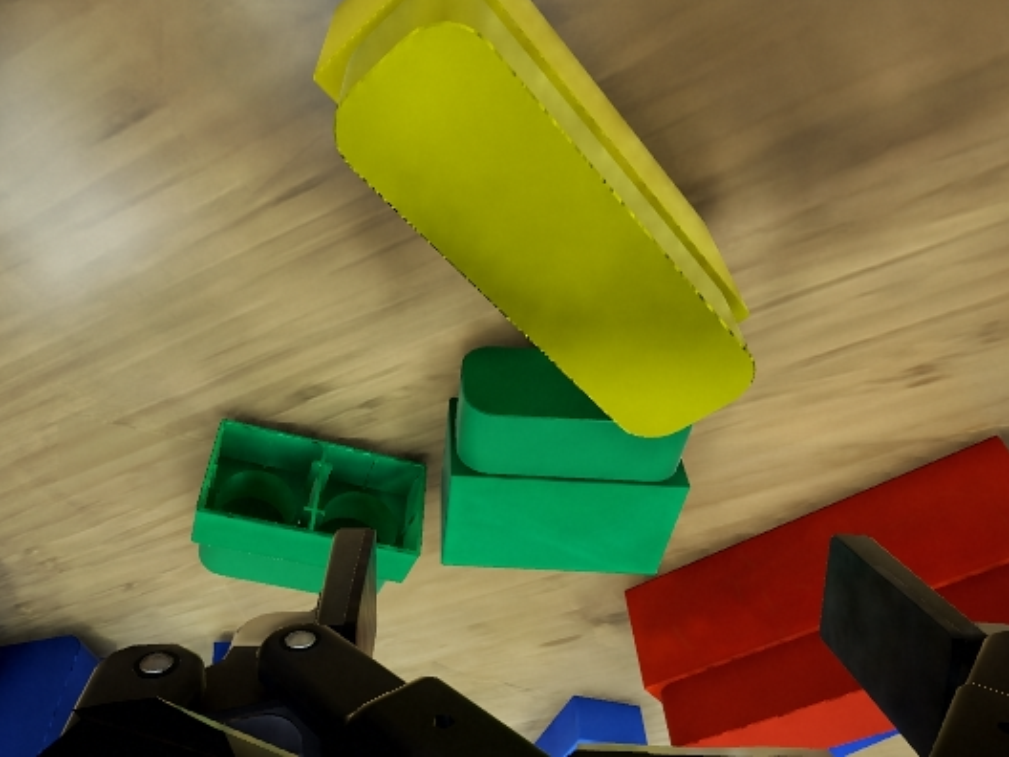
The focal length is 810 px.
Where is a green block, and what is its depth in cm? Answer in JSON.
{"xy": [247, 503], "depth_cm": 26.0}
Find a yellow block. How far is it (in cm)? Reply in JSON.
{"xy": [555, 159], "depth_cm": 12.3}
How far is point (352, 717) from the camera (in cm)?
9.2
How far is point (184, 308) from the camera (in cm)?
21.4
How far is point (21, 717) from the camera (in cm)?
29.0
